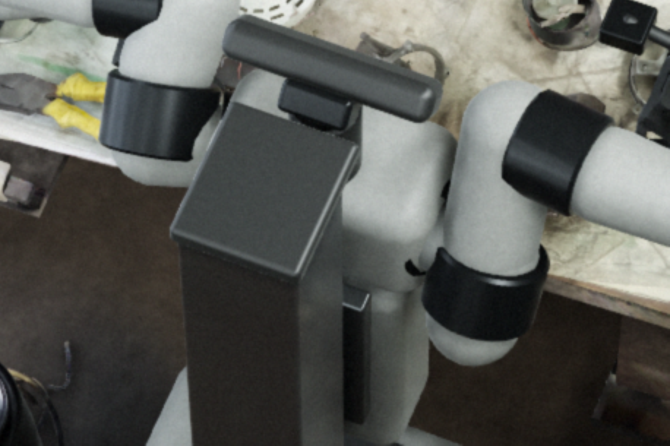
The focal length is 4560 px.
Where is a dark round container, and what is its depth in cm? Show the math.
Pixel: (585, 22)
Opposite edges: (526, 17), (596, 0)
Apparent span = sqrt((596 - 526)^2 + (17 - 0)^2) = 72 px
True span: about 6.9 cm
Depth = focal length * true span / apparent span = 4560 * 6.9 / 72 = 437.0 cm
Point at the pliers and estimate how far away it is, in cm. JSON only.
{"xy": [16, 97], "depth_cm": 433.9}
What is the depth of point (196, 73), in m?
3.774
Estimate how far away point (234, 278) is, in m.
3.557
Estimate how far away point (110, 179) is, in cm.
494.8
